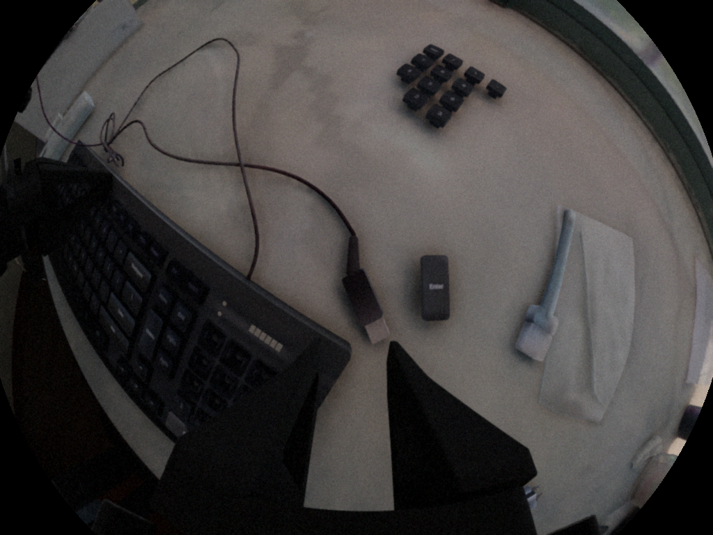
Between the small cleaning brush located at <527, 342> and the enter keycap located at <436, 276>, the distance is 0.079 m.
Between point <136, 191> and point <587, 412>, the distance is 0.439 m.
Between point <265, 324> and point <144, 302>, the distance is 0.097 m.
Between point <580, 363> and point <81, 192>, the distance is 0.485 m.
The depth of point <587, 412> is 0.130 m.
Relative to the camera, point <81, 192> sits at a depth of 0.147 m.
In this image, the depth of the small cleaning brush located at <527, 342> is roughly 0.137 m.
